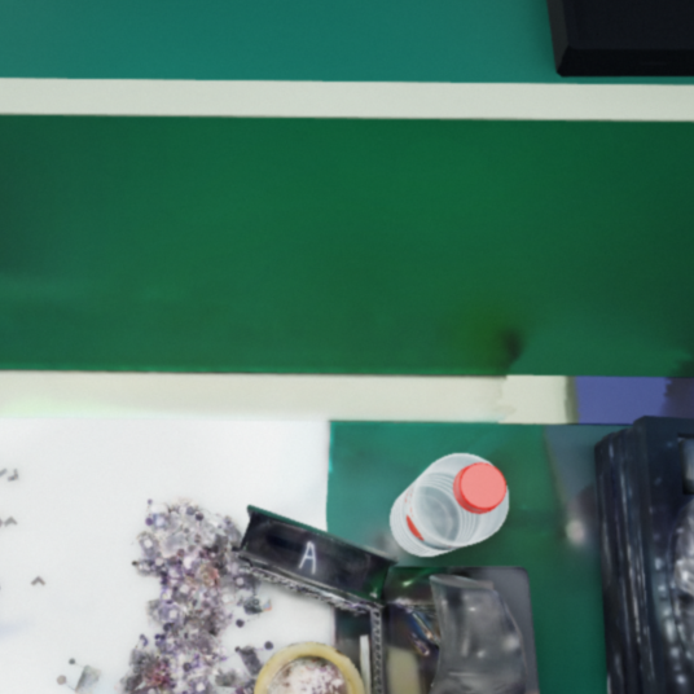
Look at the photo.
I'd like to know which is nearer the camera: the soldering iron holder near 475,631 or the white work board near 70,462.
the soldering iron holder
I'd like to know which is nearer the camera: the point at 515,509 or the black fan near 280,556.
the black fan near 280,556
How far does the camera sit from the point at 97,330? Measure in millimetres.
702mm
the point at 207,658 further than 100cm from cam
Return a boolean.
false
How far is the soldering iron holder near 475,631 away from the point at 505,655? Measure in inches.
1.0in
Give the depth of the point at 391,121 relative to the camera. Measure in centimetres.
81.0cm
